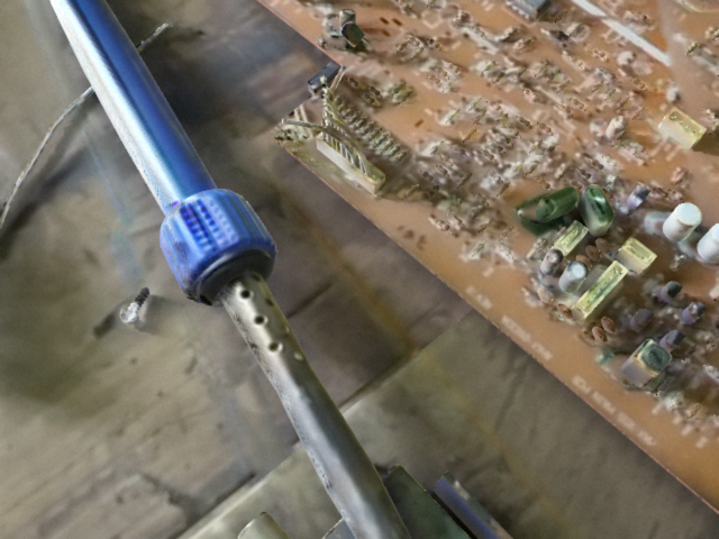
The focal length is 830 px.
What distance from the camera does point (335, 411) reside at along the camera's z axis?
0.18 m

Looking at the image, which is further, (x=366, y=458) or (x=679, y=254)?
(x=679, y=254)

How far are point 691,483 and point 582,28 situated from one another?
0.13 metres

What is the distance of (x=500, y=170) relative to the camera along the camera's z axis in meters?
0.23

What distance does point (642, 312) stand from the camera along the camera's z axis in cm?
20.8

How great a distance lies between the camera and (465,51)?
0.24 meters

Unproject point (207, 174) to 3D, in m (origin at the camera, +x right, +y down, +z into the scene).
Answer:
(-0.039, -0.024, 0.213)

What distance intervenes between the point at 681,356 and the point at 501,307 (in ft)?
0.15

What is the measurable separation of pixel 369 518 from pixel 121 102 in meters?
0.12

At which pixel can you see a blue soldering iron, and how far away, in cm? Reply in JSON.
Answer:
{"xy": [197, 249], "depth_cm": 19.4}

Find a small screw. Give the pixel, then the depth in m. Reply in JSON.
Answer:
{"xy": [128, 318], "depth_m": 0.214}

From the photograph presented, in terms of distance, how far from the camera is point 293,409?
183 mm

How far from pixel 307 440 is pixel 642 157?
123 mm

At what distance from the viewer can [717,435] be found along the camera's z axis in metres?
0.20

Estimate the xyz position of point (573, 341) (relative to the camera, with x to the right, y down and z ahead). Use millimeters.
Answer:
(54, 18, 210)

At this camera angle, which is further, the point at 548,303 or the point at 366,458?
the point at 548,303

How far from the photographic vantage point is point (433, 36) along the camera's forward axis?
24.6 cm

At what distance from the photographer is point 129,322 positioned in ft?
0.70

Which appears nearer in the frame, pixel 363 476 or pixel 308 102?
pixel 363 476
